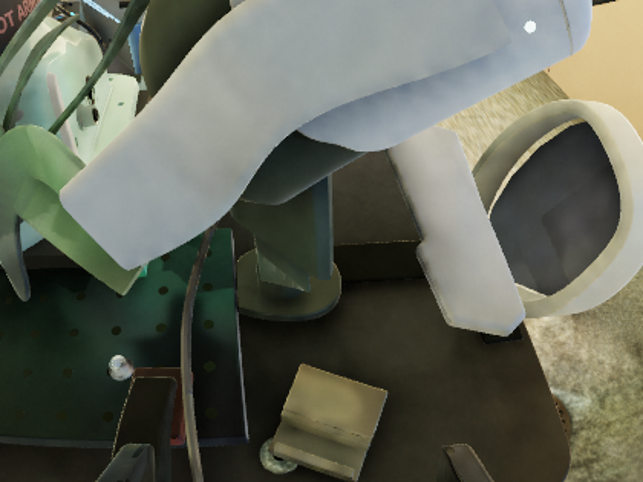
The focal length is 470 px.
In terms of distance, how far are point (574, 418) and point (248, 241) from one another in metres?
1.009

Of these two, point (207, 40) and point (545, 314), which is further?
point (545, 314)

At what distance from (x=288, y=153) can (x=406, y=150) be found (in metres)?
0.101

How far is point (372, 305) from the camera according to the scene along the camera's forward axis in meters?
0.264

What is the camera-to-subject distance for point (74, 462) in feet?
0.631

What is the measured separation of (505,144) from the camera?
250 mm

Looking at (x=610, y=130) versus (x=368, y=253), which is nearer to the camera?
(x=610, y=130)

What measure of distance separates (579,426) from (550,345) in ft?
0.765

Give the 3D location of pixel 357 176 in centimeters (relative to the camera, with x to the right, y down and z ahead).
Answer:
(2.7, -4.8, 34.3)

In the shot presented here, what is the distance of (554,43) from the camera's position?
0.097 metres

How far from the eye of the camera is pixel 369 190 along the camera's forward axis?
0.332 m

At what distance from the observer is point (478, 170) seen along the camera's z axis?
0.266 m

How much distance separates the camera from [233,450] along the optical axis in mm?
204

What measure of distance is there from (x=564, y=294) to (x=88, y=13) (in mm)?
678

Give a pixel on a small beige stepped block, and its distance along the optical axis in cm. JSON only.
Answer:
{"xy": [339, 412], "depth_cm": 20.1}

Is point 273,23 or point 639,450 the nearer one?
point 273,23

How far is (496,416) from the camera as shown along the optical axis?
21.5cm

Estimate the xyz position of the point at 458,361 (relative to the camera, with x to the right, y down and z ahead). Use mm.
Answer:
(74, 65, 238)
